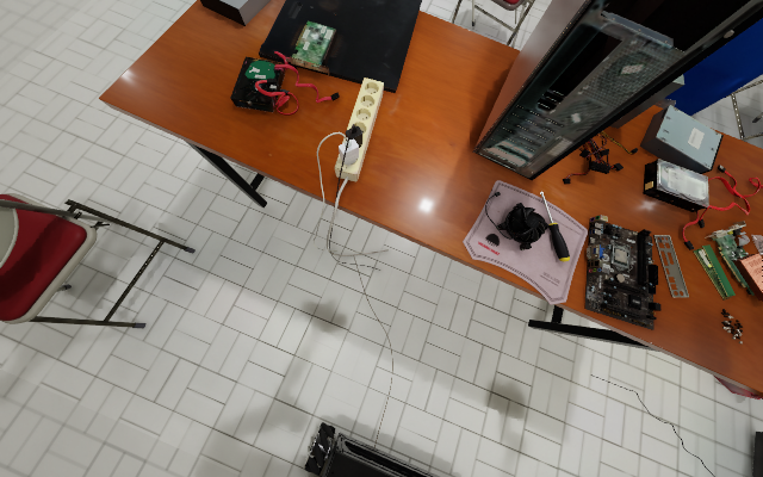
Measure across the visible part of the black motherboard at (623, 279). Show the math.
Actual size ≈ 24.0 cm
Endpoints: (622, 320), (626, 229)
Size in pixels = √((626 - 622)² + (320 - 229)²) = 91 px
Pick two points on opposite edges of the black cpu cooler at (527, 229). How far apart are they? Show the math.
Actual size ≈ 8.9 cm
Endpoints: (509, 213), (538, 239)
Size in pixels = √((538 - 509)² + (239 - 213)²) = 39 px
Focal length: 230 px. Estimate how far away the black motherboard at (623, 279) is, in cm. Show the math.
Distance = focal length · actual size / size in pixels = 230 · 24.0 / 91 = 60.7 cm
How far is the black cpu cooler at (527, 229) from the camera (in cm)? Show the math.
Distance = focal length · actual size / size in pixels = 230 · 8.9 / 39 = 52.5 cm
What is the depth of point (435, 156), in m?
0.62
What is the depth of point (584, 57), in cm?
64.5
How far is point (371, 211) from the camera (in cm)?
56.7
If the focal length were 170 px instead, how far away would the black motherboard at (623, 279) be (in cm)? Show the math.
Distance = focal length · actual size / size in pixels = 170 · 24.0 / 91 = 44.8 cm
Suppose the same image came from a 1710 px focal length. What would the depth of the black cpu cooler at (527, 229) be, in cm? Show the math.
Distance = focal length · actual size / size in pixels = 1710 · 8.9 / 39 = 390.2 cm
